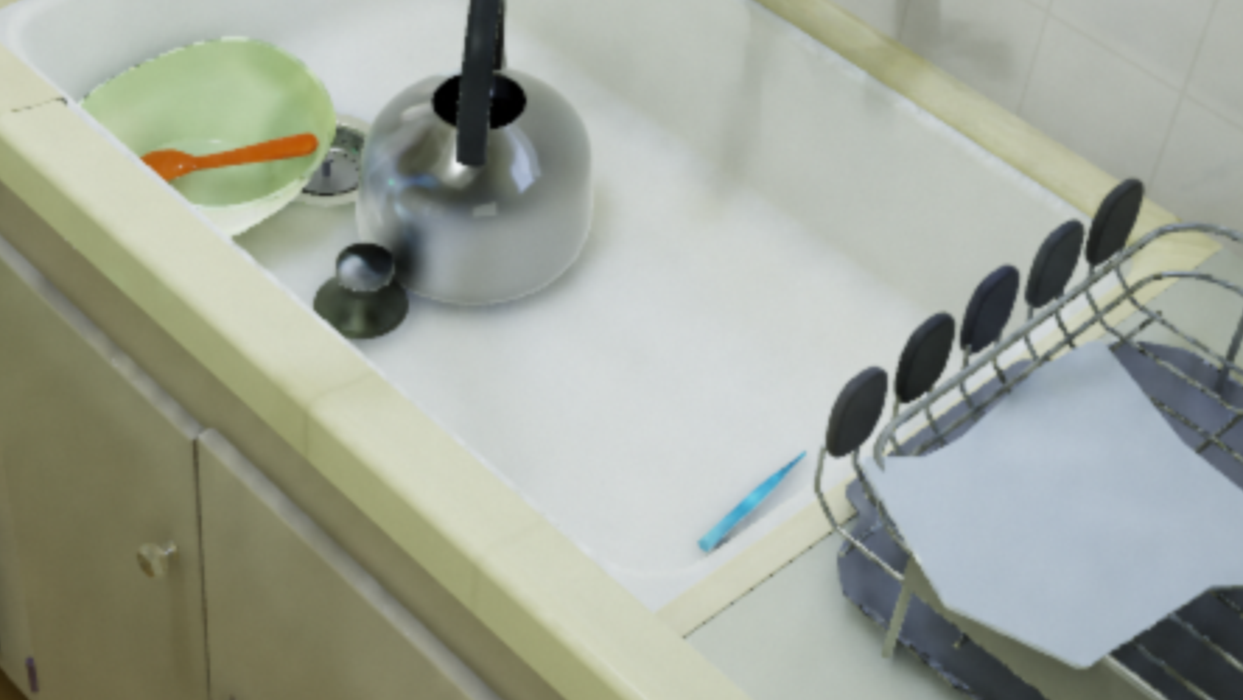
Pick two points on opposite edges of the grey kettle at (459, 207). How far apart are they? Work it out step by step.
True span ≈ 18.9 cm
Opposite edges: (403, 286), (550, 84)
Span in the image = √((550 − 403)² + (286 − 84)²) = 250 px
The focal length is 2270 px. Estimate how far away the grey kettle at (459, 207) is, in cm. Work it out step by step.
Distance from the camera = focal length × true span ÷ span in the image = 2270 × 18.9 ÷ 250 = 171.6 cm
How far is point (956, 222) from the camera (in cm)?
163.1
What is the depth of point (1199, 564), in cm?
119.4
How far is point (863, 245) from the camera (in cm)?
170.5
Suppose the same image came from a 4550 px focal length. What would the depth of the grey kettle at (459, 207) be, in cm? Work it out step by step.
Distance from the camera = focal length × true span ÷ span in the image = 4550 × 18.9 ÷ 250 = 344.0 cm
